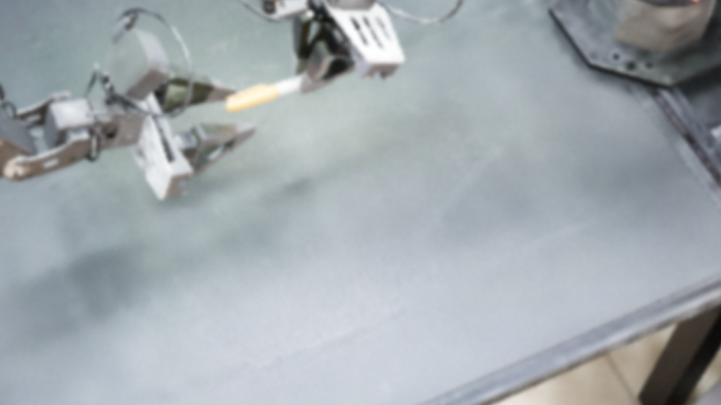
Prompt: Depth reading at point (233, 136)?
Response: ~1.18 metres

Prompt: From where this photo was taken, how far away is point (280, 356)?
Response: ~1.20 metres

Prompt: Would you say point (450, 68) or point (672, 397) is farther from the camera?
Response: Point (672, 397)

Prompt: what is distance of point (477, 196) to the camera
Response: ~1.29 metres

Prompt: I want to know how far point (185, 210) is from the camera.
Response: ~1.28 metres

Prompt: distance camera point (487, 122)
Response: ~1.34 metres

Prompt: Tell me the distance between point (487, 122) and point (185, 210).
Response: ~0.33 metres

